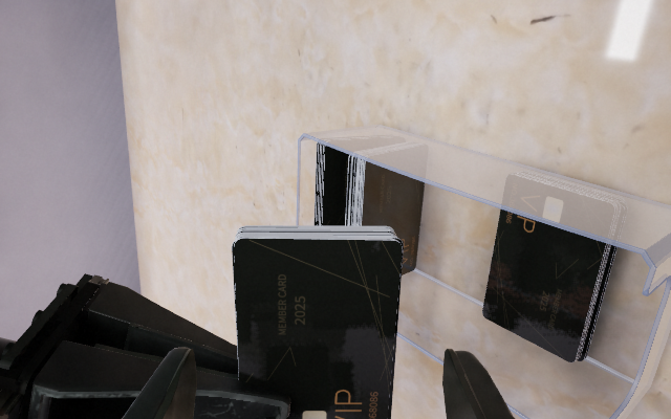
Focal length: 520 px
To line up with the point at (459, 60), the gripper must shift right.
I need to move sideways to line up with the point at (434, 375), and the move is 0.071 meters right.
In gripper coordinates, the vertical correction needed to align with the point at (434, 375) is 0.132 meters down.
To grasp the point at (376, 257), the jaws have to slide right.
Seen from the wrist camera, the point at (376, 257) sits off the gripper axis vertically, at 0.024 meters up.
